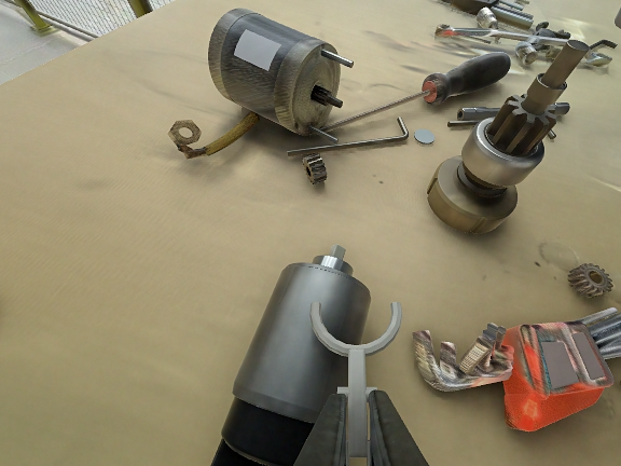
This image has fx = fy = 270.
**Can you measure the shift fork seen at <356, 405> to the screwdriver seen at <488, 64>? Answer in a sentence.**
I'd say 0.321 m.

**What distance separates the point at <178, 255> from the point at <565, 342>? Tell me briefly.**
Best guess: 0.225 m.

**How long would a straight line from the point at <516, 451> to the point at <223, 319> be? Tell me briefly.**
0.167 m or so.

